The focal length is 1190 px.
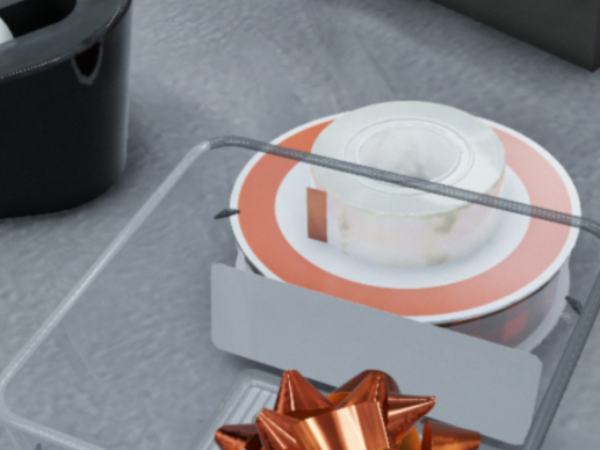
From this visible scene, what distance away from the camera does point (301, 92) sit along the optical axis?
1.457 ft

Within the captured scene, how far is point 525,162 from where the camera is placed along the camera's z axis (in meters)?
0.367

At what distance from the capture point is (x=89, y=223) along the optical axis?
0.392 m

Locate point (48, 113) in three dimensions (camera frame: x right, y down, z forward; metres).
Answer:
(-0.078, -0.035, 0.365)

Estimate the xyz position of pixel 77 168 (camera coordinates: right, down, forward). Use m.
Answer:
(-0.073, -0.019, 0.385)

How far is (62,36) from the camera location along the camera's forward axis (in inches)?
14.23

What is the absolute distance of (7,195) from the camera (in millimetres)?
385

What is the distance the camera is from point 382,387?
0.938 feet

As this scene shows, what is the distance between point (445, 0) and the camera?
1.591ft

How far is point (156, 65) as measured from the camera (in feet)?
1.525

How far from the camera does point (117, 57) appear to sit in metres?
0.371
